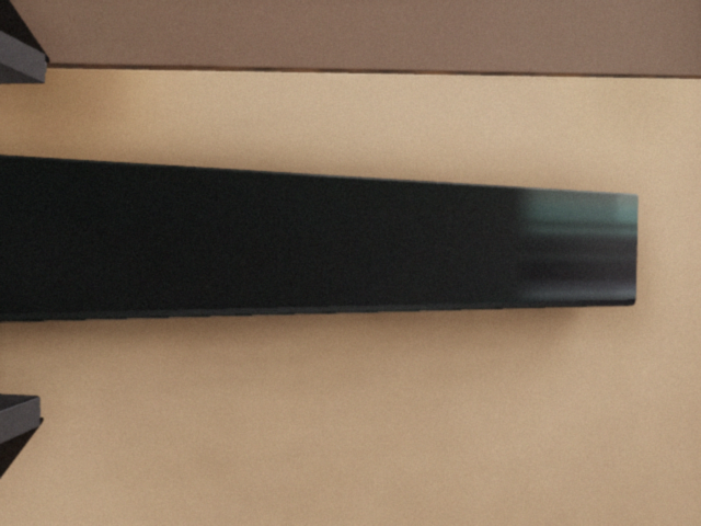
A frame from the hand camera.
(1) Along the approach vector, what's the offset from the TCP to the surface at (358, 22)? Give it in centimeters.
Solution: About 7.3 cm
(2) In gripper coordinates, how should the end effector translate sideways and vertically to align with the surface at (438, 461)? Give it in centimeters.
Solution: Right by 9.9 cm / down by 7.3 cm
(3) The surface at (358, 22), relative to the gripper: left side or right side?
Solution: Right
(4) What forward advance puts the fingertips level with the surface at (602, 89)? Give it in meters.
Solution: About 0.124 m
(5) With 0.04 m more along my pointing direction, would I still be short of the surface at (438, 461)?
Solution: Yes
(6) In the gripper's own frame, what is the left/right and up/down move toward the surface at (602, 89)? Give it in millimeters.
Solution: Right by 161 mm / up by 58 mm
